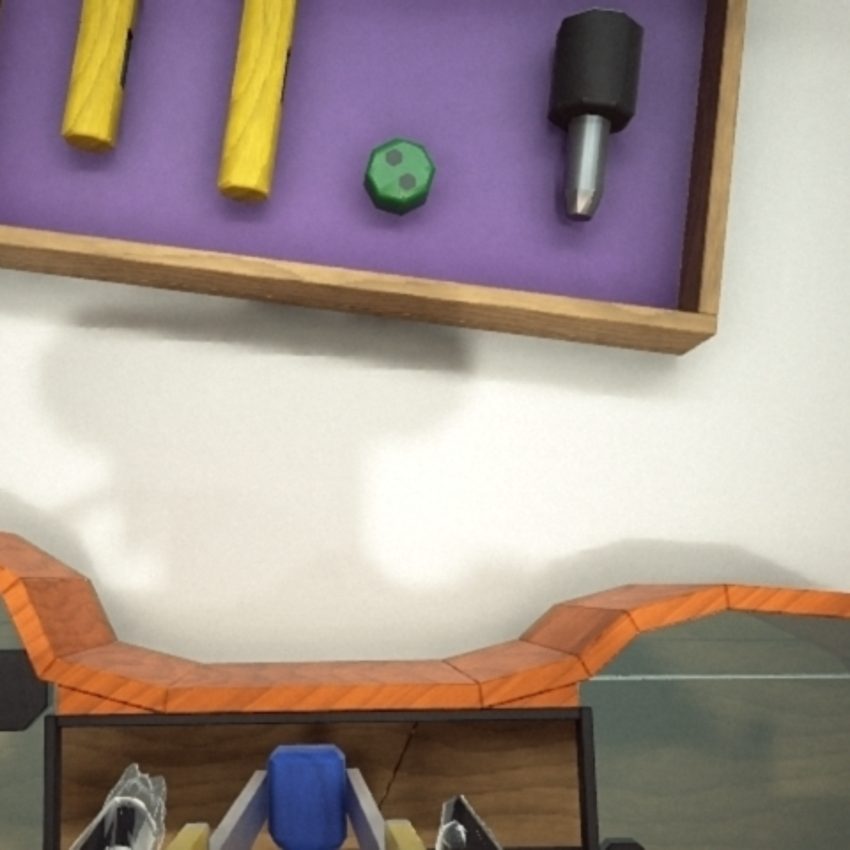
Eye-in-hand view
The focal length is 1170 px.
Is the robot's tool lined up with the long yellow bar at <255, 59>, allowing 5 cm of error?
Yes
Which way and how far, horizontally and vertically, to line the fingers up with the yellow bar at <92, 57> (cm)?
4.3 to the left and 3.6 up
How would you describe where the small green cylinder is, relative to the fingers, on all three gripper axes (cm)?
2.2 to the right, 1.4 up and 17.0 forward
